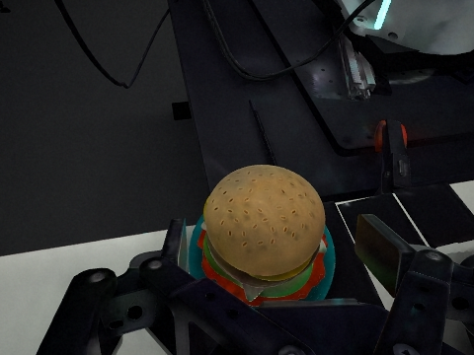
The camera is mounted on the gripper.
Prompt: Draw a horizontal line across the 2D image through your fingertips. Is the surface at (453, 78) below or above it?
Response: Above.

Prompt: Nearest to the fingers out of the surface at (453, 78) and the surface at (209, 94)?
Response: The surface at (209, 94).

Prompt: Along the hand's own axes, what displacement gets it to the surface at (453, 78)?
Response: 11.3 inches right, then 2.6 inches up, then 10.5 inches forward.

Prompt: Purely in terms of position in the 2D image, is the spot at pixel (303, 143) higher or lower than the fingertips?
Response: Higher.

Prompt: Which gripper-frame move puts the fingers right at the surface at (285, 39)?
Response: 3.3 inches right, then 4.7 inches up, then 13.6 inches forward.

